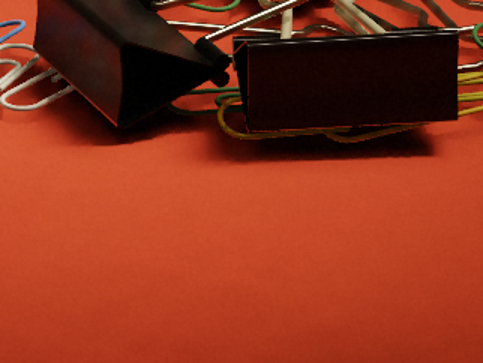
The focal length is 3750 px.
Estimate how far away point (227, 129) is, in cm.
55.7
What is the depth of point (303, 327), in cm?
50.4
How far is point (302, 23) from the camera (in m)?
0.60
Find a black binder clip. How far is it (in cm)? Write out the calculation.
Pixel: (405, 81)
Edge pixels: (232, 65), (458, 53)
Size in pixels = √((458 - 232)² + (65 - 53)²) = 226 px
True size ≈ 3.5 cm
Distance from the camera = focal length × true size / size in pixels = 3750 × 3.5 / 226 = 58.1 cm
